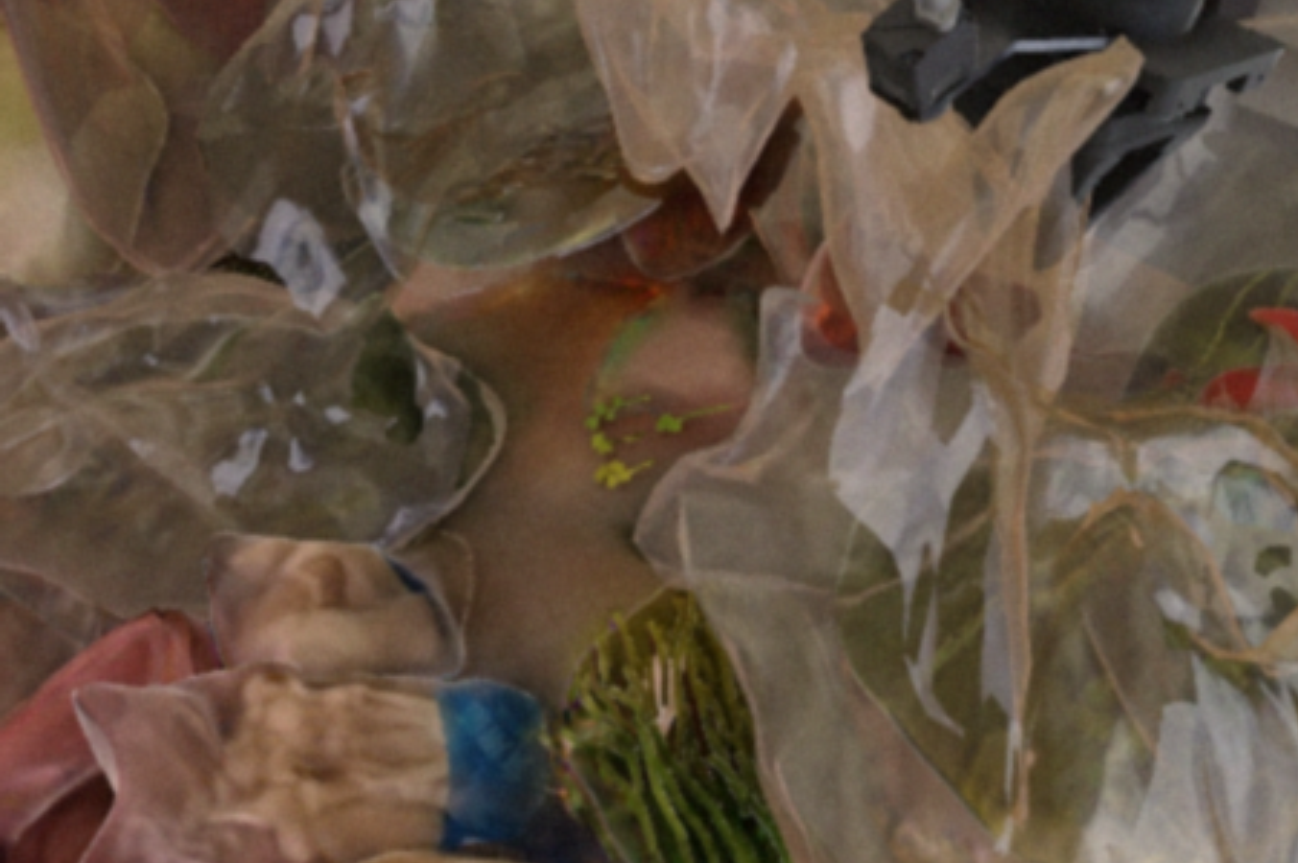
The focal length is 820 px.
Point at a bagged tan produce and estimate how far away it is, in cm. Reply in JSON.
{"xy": [248, 806], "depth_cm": 35.1}
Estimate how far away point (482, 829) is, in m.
0.433
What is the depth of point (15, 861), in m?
0.472
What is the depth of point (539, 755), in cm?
46.4
